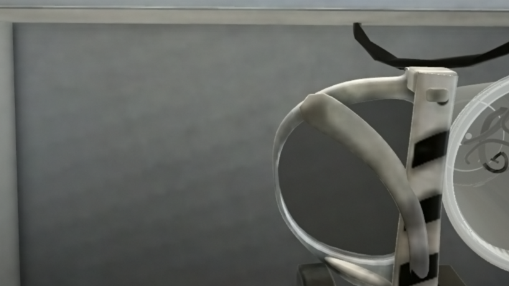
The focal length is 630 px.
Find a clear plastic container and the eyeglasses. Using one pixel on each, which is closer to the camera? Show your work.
Clear plastic container: pixel (464, 98), depth ≈ 39.1 cm
Eyeglasses: pixel (379, 221), depth ≈ 15.5 cm
Depths: 15.5 < 39.1
Closer: eyeglasses
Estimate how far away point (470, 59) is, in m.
0.278
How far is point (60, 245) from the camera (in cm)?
51.1
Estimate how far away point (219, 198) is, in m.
0.500
